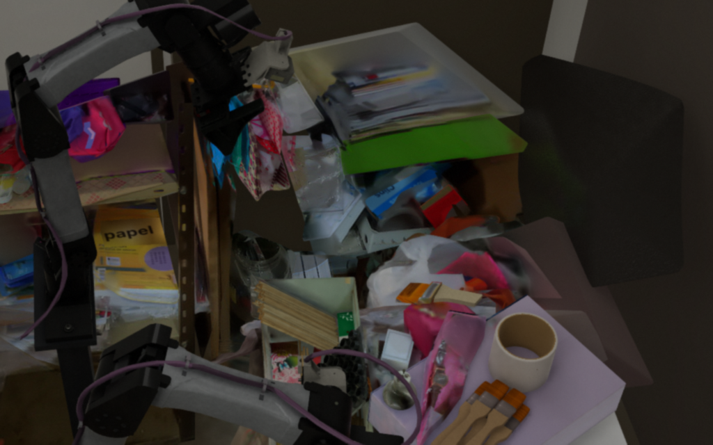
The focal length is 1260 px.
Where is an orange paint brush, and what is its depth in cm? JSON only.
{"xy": [424, 293], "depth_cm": 189.6}
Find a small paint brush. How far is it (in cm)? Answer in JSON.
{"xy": [496, 416], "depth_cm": 169.3}
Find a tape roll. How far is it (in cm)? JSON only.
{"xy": [526, 379], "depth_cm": 172.0}
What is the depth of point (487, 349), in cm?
179.2
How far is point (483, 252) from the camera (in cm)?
235.5
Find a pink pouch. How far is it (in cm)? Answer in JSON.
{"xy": [456, 347], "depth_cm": 177.5}
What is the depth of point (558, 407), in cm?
173.0
